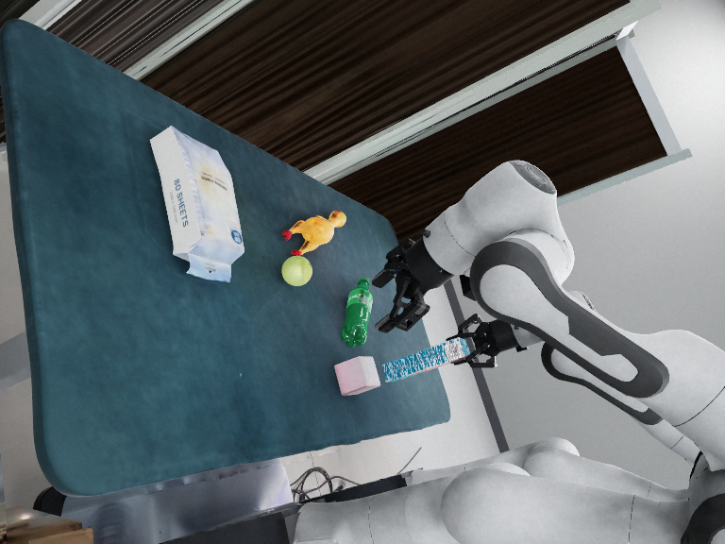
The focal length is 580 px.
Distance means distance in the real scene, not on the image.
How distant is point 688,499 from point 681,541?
7.9cm

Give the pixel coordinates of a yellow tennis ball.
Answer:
(298, 265)

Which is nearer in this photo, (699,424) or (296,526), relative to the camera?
(699,424)

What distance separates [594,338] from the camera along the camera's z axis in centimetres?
67.3

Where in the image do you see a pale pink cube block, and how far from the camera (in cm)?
(364, 375), 129.3 cm

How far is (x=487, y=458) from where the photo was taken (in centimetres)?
138.8

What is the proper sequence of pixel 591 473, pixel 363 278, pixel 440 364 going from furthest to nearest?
pixel 363 278 > pixel 440 364 > pixel 591 473

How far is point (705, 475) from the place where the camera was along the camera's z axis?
28.71 inches

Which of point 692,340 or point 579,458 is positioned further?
point 579,458

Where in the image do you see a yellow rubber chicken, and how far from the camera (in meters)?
[317,226], 1.403 meters

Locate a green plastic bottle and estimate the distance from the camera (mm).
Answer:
[358, 337], 1388 mm

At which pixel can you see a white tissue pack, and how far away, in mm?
(210, 227), 982 mm

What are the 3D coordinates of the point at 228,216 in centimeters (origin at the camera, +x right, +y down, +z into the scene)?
(-23.7, -9.8, 103.7)

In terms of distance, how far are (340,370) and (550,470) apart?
1.618 ft

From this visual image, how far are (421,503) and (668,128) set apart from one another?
1.470m

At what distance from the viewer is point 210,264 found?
1023 mm

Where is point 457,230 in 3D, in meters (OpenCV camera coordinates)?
(0.129, -0.056, 0.797)

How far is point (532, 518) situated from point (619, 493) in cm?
13.0

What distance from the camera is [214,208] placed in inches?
39.76

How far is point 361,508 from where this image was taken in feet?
3.153

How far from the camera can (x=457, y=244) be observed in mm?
800

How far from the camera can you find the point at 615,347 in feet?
2.193
